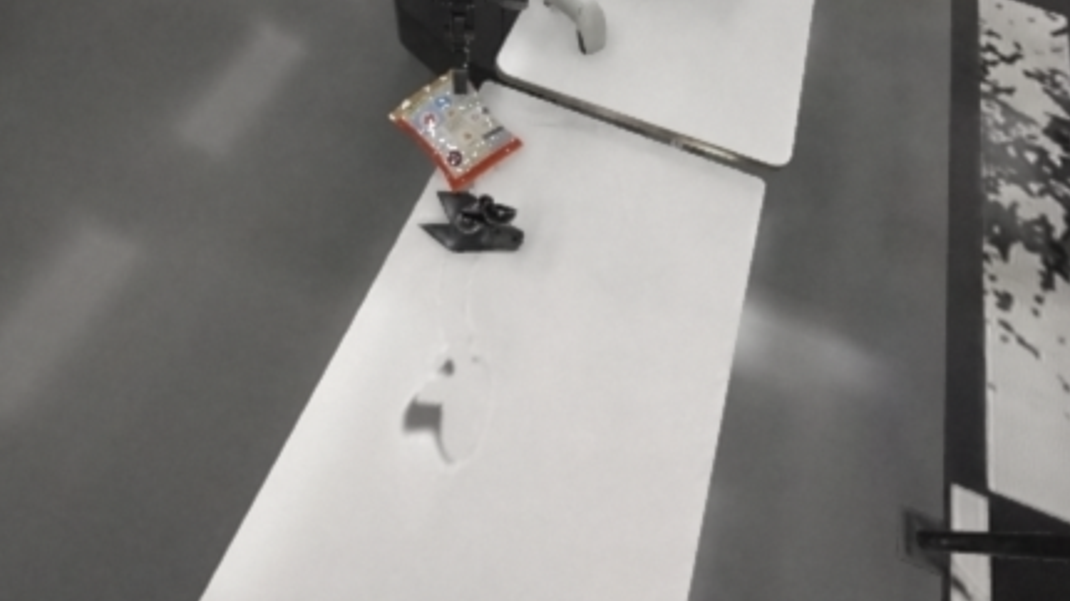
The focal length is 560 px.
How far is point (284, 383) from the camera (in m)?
1.499
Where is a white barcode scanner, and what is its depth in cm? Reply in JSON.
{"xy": [592, 33], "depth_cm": 109.4}
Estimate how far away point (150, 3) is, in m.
2.050
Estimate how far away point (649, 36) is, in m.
1.173
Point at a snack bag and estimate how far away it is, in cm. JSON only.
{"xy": [445, 135], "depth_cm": 99.1}
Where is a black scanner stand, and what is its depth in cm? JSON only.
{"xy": [495, 222], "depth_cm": 80.7}
